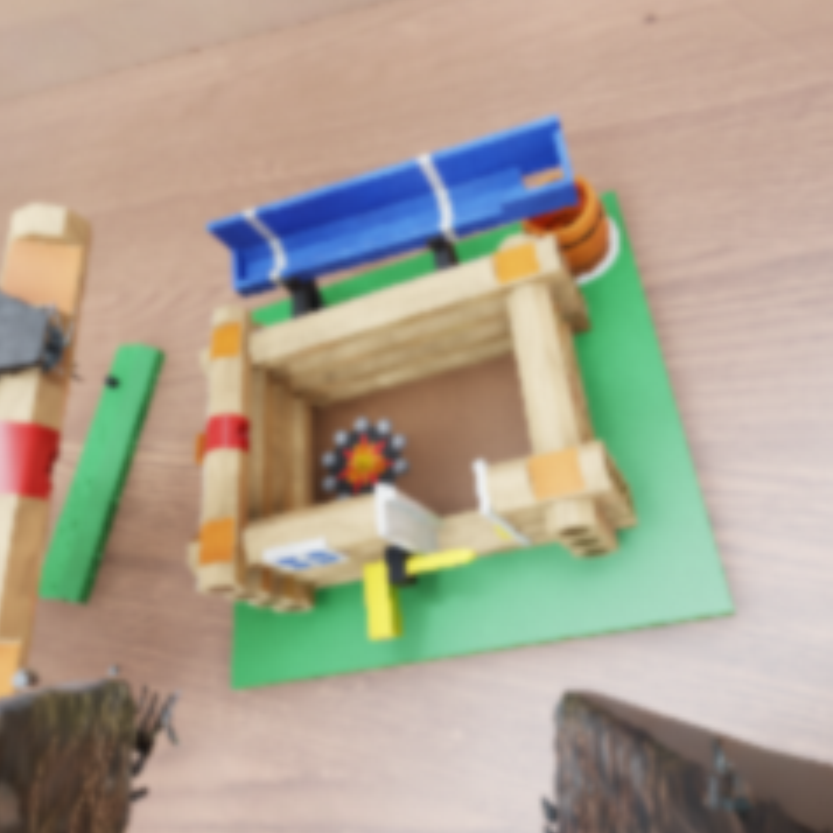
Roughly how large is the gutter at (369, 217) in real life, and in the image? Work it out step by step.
Real span ≈ 18.7 cm
Opposite edges: (231, 258), (570, 158)
Span in the image = √((570 - 231)² + (258 - 158)²) = 353 px
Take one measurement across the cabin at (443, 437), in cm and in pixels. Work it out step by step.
Real span ≈ 21.1 cm
Opposite edges: (248, 467), (675, 402)
Span in the image = √((675 - 248)² + (467 - 402)²) = 432 px
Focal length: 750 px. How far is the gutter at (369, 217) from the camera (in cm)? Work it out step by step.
Distance = focal length × real span / span in the image = 750 × 18.7 / 353 = 39.7 cm
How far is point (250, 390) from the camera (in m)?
0.383
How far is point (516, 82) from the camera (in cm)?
50.9
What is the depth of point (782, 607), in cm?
31.5
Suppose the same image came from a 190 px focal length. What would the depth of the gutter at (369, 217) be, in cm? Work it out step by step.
Distance = focal length × real span / span in the image = 190 × 18.7 / 353 = 10.1 cm
